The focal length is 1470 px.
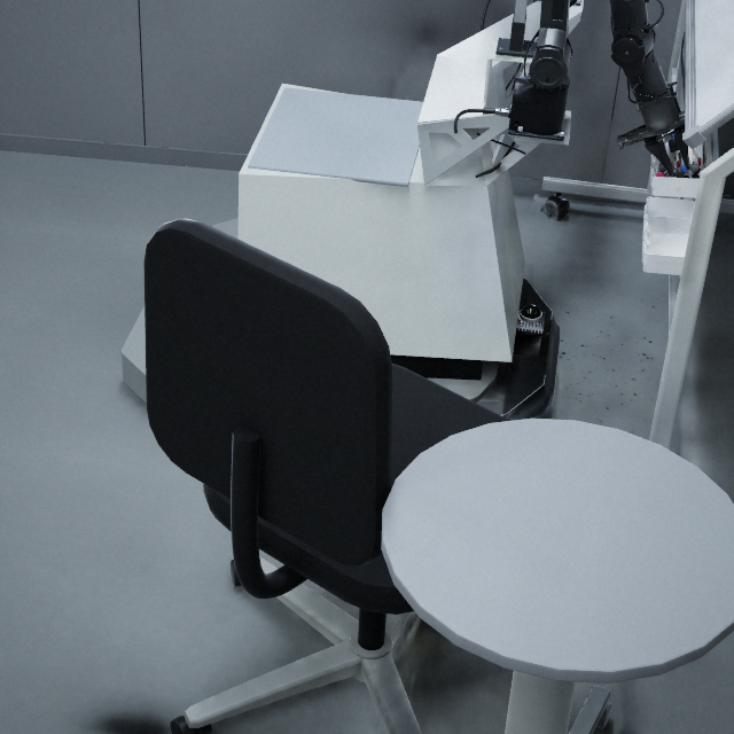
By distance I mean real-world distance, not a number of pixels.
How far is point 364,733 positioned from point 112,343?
47.44 inches

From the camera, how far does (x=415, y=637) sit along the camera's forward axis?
100.05 inches

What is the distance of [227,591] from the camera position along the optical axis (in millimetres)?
2614

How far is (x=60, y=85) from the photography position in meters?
3.800

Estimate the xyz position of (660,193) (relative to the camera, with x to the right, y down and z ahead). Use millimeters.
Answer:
(500, -297, 2506)

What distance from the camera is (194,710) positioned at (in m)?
2.297

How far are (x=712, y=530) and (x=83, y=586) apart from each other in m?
1.280

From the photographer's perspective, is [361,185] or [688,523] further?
[361,185]

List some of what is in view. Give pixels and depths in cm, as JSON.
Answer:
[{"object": "office chair", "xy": [318, 407], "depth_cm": 175.8}, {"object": "side table", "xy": [594, 537], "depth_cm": 171.8}]

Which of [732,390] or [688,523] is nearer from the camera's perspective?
[688,523]

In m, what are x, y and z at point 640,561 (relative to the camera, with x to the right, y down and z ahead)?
(0.315, 0.224, 1.687)

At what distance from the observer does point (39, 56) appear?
3759 mm

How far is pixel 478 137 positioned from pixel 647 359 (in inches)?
33.49

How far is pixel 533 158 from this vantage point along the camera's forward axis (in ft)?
12.388

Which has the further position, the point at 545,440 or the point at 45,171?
the point at 45,171

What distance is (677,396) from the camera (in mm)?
2543

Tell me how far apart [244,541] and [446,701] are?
2.150 feet

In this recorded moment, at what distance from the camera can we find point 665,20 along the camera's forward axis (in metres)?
3.525
